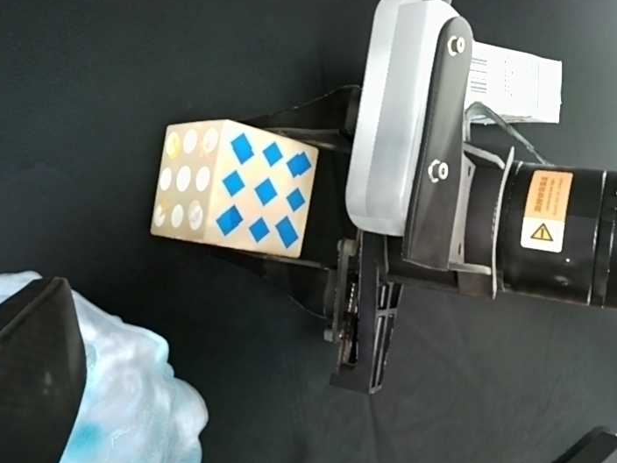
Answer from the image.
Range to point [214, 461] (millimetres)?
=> 389 mm
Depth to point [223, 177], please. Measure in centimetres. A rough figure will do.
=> 31 cm
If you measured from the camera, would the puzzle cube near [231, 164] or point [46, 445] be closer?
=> point [46, 445]
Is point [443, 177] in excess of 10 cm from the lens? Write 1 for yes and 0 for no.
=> 1
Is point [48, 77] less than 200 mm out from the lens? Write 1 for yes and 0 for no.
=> 0
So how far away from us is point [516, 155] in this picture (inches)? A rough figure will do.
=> 21 in
